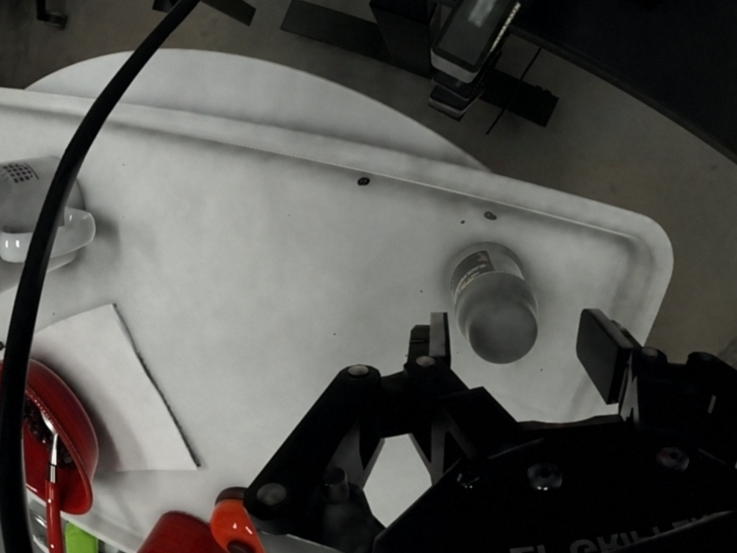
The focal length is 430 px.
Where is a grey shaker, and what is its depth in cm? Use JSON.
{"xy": [502, 265], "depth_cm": 20.4}
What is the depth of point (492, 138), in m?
0.927
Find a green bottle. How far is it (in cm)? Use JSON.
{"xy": [86, 551], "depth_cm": 30.4}
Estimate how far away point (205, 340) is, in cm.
25.0
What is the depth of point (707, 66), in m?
0.156
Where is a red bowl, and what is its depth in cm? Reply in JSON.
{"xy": [59, 401], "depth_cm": 23.3}
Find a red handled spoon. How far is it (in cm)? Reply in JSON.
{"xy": [56, 521], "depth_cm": 22.4}
